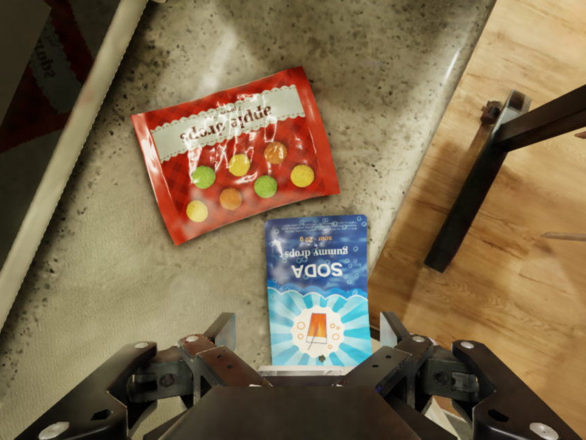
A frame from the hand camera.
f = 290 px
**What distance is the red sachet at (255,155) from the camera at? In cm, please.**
21.7 centimeters

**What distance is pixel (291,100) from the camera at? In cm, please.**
22.0 centimeters

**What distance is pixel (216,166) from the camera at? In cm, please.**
22.2 centimeters

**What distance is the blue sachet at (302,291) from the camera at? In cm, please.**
23.1 centimeters

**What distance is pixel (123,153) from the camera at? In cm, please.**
24.5 centimeters

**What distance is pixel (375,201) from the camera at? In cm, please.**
23.1 centimeters

